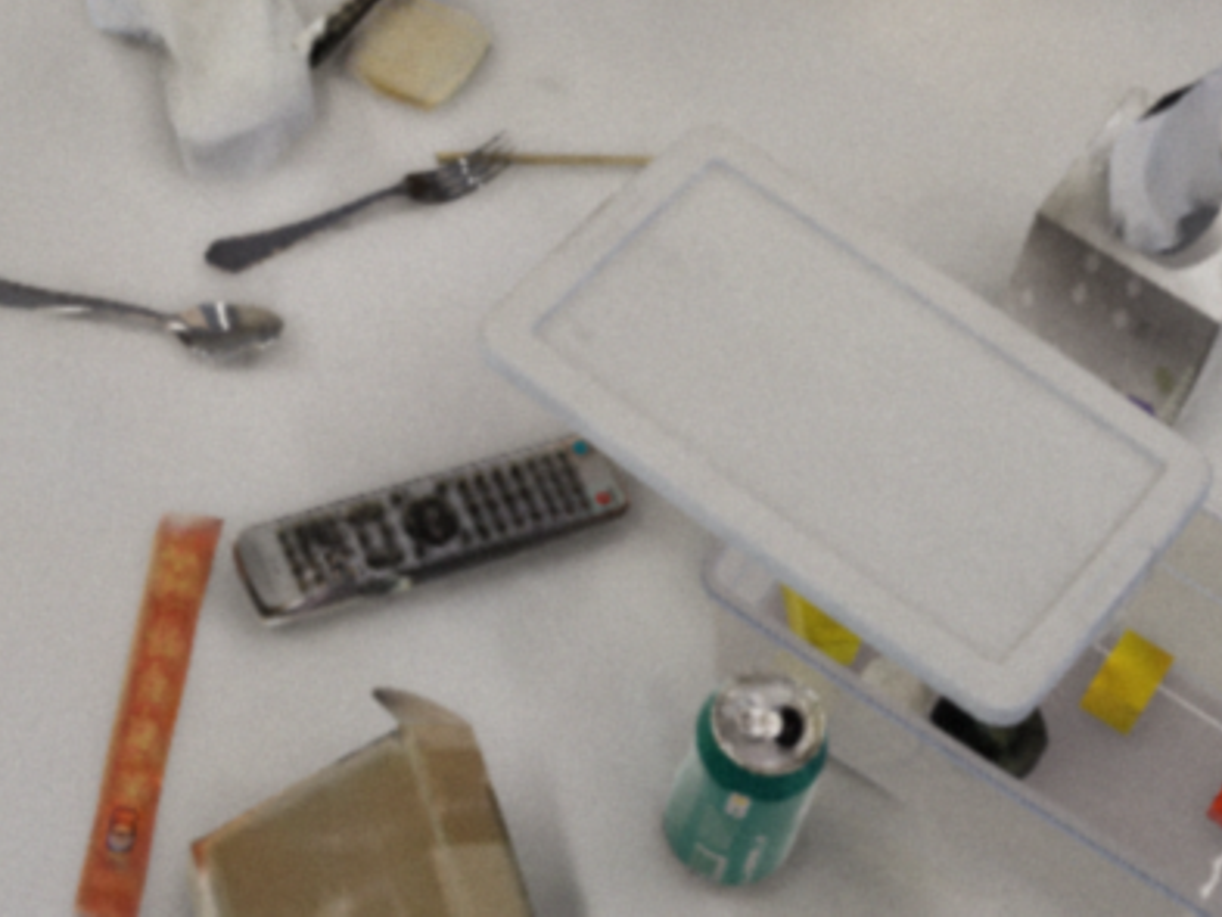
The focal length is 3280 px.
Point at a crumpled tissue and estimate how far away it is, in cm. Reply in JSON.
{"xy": [212, 51], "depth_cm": 178.9}
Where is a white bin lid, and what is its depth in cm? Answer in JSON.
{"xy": [915, 467], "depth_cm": 162.1}
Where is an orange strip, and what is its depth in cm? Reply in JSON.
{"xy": [132, 741], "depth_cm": 158.8}
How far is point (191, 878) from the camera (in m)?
1.54
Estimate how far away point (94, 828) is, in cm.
156.2
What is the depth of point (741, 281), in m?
1.67
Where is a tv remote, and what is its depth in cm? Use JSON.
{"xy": [530, 489], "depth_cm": 168.8}
